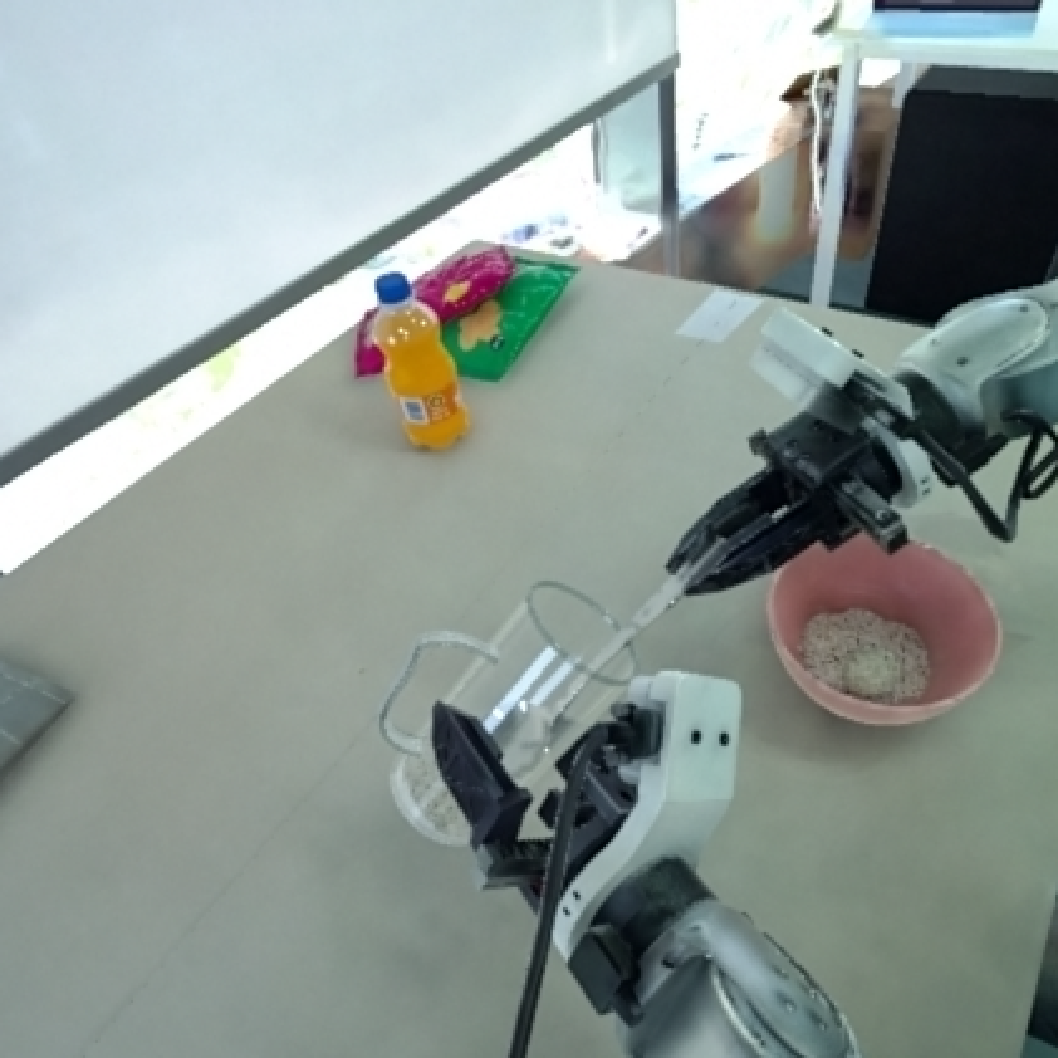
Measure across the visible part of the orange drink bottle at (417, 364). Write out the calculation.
Physical span ~ 13.7 cm
Edges: (396, 304), (447, 446)
Span in the image = sqrt((447 - 396)**2 + (446 - 304)**2) = 151 px
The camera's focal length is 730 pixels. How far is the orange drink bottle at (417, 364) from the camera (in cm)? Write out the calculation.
Distance from the camera = focal length * physical span / span in the image = 730 * 13.7 / 151 = 66.2 cm
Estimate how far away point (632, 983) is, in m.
0.240
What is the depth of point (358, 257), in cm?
102.7
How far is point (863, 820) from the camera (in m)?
0.419
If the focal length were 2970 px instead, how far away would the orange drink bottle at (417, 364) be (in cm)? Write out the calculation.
Distance from the camera = focal length * physical span / span in the image = 2970 * 13.7 / 151 = 269.5 cm
